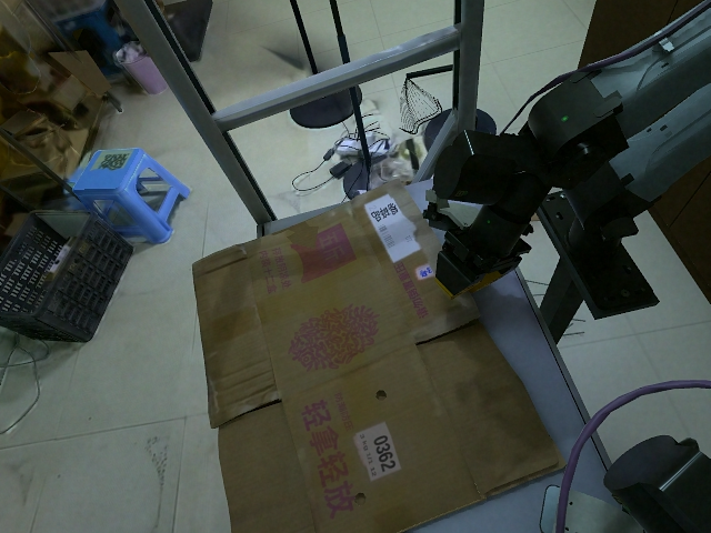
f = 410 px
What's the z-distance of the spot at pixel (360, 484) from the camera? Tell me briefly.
492 mm from the camera.
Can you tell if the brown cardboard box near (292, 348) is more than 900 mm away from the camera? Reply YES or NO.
NO.
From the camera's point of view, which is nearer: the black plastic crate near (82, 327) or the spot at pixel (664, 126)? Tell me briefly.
The spot at pixel (664, 126) is nearer the lens.
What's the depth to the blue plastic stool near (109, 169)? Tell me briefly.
Looks like 1739 mm.
